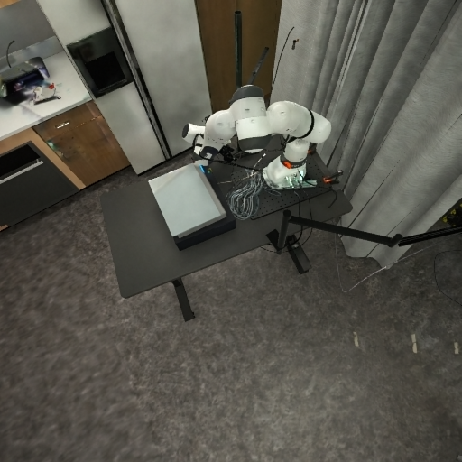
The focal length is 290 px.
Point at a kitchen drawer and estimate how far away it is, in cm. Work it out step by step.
Pixel: (73, 120)
Endpoints: (63, 112), (70, 129)
Apparent span = sqrt((70 - 63)^2 + (129 - 112)^2) = 18 px
Physical span: about 13.0 cm
Distance = focal length * physical span / apparent span = 290 * 13.0 / 18 = 209.4 cm
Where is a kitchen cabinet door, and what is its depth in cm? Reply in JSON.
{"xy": [90, 158], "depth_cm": 250.6}
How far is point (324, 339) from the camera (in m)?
2.122
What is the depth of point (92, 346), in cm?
222.5
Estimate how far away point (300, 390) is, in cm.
200.2
